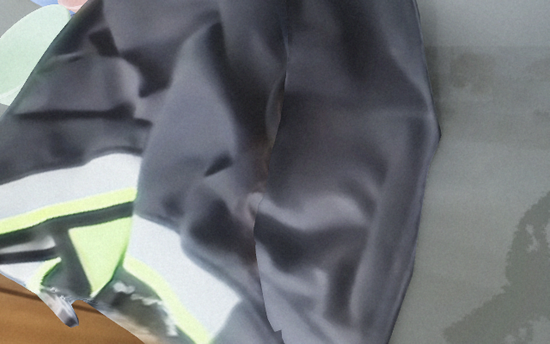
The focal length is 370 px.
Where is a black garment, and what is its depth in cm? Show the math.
Pixel: (309, 219)
Edges: (269, 160), (426, 182)
Apparent size = sqrt((426 - 269)**2 + (182 - 160)**2) = 159 px
True size ~ 11.2 cm
Depth = focal length * true size / apparent size = 370 * 11.2 / 159 = 26.1 cm
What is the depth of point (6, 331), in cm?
62.4
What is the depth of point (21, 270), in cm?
35.4
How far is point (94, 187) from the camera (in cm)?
32.9
